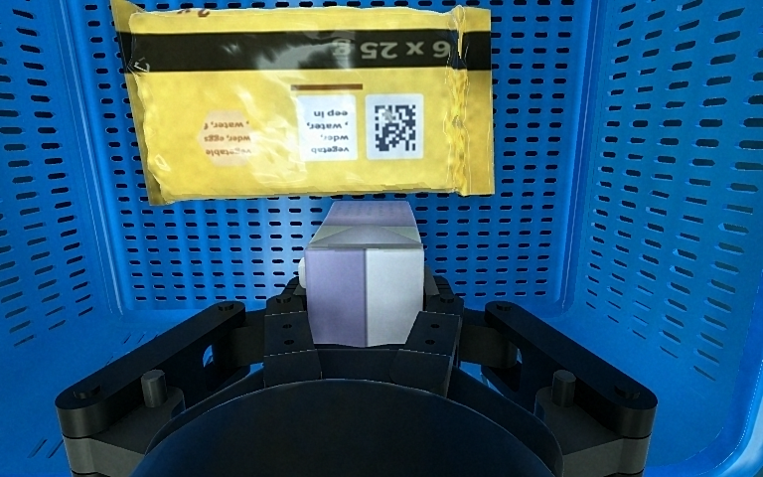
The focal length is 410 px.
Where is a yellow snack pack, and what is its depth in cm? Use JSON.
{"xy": [265, 116], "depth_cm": 16.1}
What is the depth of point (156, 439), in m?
0.082
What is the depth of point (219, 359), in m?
0.135
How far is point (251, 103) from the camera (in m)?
0.160
